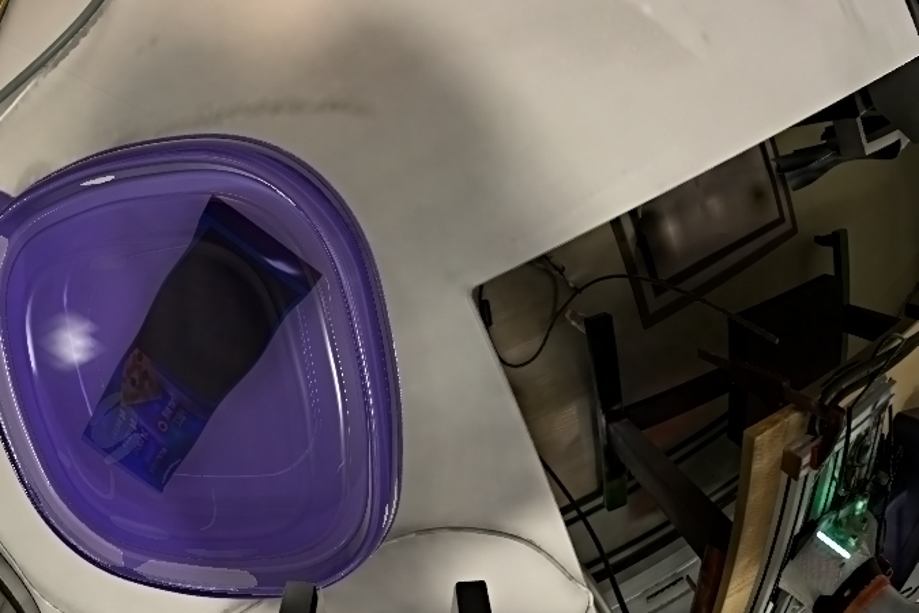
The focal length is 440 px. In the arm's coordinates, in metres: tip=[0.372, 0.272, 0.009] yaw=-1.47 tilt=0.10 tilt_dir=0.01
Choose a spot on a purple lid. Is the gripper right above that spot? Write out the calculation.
Purple lid: at (174, 395)
Going straight down, the gripper lands at: (389, 513)
Offset right in the image ~ -0.072 m
Offset up in the image ~ 0.037 m
Image right, in the arm's axes = (cos(yaw), sin(yaw)) = (cos(-1.47), sin(-1.47)) = (0.101, -0.995)
Image up, in the arm's axes = (-sin(yaw), cos(yaw)) = (0.995, 0.101)
Move = offset right * image right + offset up * image up = -0.072 * (0.101, -0.995) + 0.037 * (0.995, 0.101) = (0.030, 0.075) m
Target = tip + move = (0.372, 0.272) + (0.030, 0.075) = (0.402, 0.347) m
Length of the move = sqrt(0.030**2 + 0.075**2) = 0.081 m
Lined up (within 0.02 m)? 0.081 >= 0.02, so no
